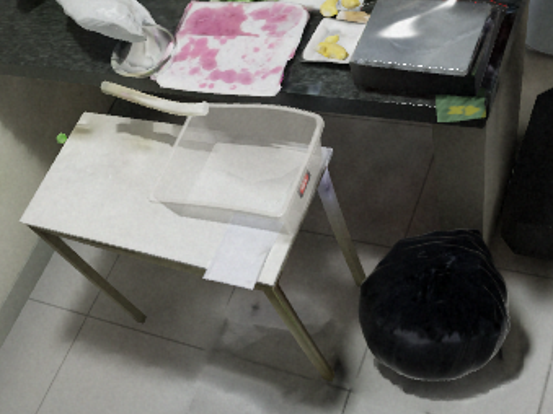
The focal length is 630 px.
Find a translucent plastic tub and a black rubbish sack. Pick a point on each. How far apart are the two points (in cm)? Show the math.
Translucent plastic tub: at (274, 145), depth ≈ 178.9 cm
Black rubbish sack: at (462, 320), depth ≈ 184.6 cm
Gap across the image ≈ 74.1 cm
Depth gap = 184.6 − 178.9 = 5.7 cm
Total distance = √(gap across the image² + depth gap²) = √(74.1² + 5.7²) = 74.3 cm
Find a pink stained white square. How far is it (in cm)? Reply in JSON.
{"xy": [260, 35], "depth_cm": 176.0}
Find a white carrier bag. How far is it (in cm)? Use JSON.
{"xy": [75, 2], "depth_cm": 180.9}
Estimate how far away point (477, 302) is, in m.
1.838
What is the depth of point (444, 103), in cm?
148.7
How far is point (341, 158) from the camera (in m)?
2.712
